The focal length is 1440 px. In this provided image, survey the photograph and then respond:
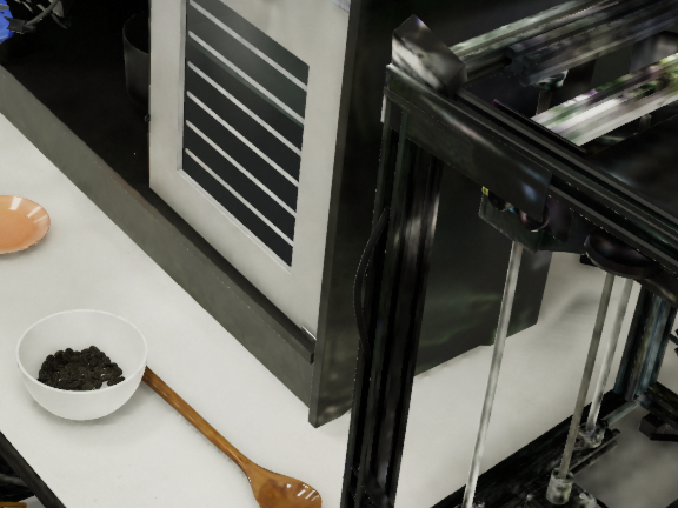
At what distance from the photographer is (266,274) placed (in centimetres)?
130.0

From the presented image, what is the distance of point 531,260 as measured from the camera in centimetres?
137.8

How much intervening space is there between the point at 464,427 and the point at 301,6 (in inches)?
16.83

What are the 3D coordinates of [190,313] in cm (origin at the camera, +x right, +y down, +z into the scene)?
(-14.6, 5.8, 141.4)

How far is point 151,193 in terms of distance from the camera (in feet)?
4.703

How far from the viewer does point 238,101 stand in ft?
4.130

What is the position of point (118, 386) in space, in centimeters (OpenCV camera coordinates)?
(-19.1, 11.5, 124.7)

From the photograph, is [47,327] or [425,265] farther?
[47,327]

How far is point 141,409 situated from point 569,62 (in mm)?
567

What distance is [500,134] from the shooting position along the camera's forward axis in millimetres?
808

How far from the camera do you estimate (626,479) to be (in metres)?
1.282

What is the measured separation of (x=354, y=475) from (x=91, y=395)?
0.959ft

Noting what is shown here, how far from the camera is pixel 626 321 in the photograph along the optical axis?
146.6 cm

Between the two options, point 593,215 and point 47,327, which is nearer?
point 593,215

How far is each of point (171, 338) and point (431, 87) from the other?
0.608 m

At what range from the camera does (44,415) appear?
128.1 cm

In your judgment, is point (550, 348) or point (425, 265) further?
point (550, 348)
